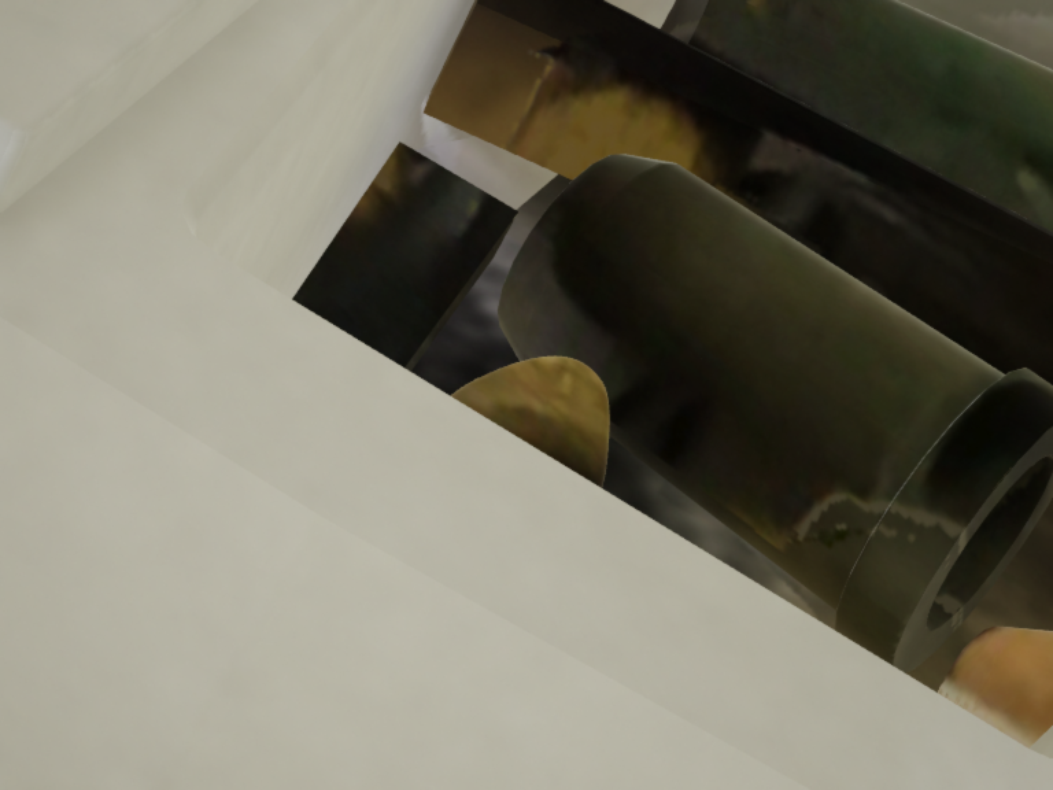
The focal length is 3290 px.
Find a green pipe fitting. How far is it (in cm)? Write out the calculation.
Pixel: (900, 461)
Endpoints: (525, 241), (1015, 553)
Size in the image = √((1015 − 525)² + (553 − 241)²) = 581 px
Actual size ≈ 10.2 cm
Depth = focal length × actual size / size in the image = 3290 × 10.2 / 581 = 57.8 cm
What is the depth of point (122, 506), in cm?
44.6
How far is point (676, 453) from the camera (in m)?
0.561
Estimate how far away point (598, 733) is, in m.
0.444
